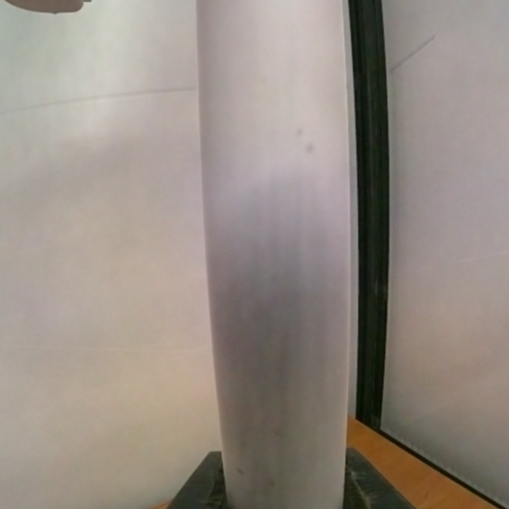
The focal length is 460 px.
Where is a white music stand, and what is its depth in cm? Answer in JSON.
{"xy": [286, 422], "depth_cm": 5.5}
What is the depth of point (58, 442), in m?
0.427
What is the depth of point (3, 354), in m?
0.373
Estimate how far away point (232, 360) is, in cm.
5.5
